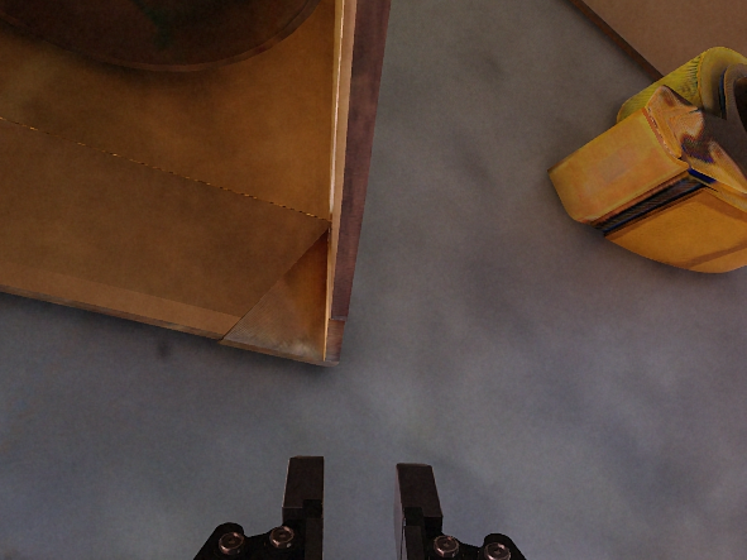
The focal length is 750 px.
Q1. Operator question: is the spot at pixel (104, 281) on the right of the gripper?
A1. no

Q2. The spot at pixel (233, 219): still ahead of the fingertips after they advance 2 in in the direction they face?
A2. yes

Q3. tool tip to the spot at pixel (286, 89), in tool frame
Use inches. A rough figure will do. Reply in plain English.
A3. Should be 1 in to the left, 3 in up and 6 in forward.

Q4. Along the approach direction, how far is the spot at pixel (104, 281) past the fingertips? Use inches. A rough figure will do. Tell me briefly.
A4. 2 in along the approach axis.

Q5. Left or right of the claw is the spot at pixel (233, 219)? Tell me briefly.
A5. Easy: left.

